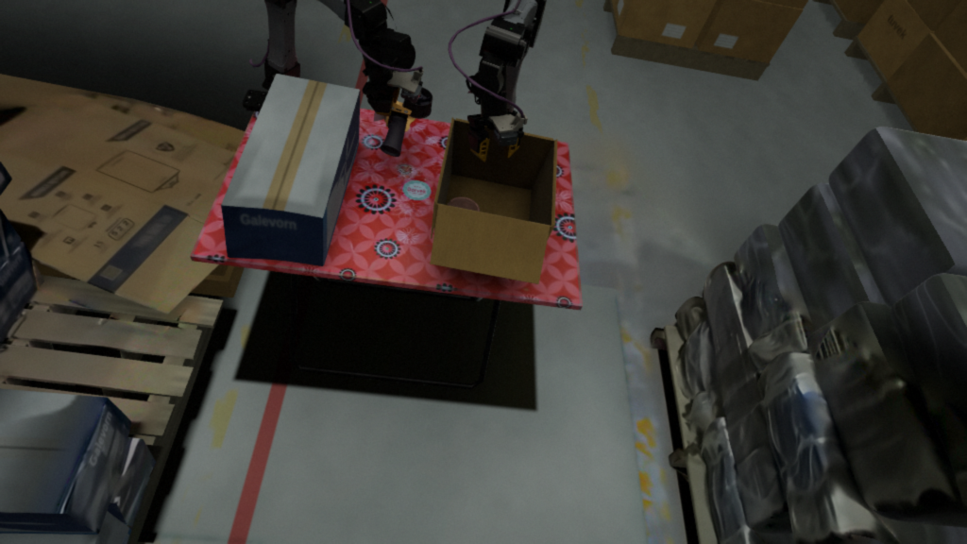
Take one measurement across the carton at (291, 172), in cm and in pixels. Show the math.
Physical size ≈ 26.8 cm
Opposite edges: (239, 157), (346, 188)
Apparent size = √((346 − 239)² + (188 − 157)²) = 111 px
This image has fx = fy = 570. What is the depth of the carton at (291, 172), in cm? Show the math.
Depth = focal length × physical size / apparent size = 570 × 26.8 / 111 = 137.6 cm
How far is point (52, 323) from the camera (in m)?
1.758
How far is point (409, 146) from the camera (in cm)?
163.2
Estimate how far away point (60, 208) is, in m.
1.873
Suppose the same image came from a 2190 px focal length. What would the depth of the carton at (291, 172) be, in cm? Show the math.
Depth = focal length × physical size / apparent size = 2190 × 26.8 / 111 = 528.8 cm
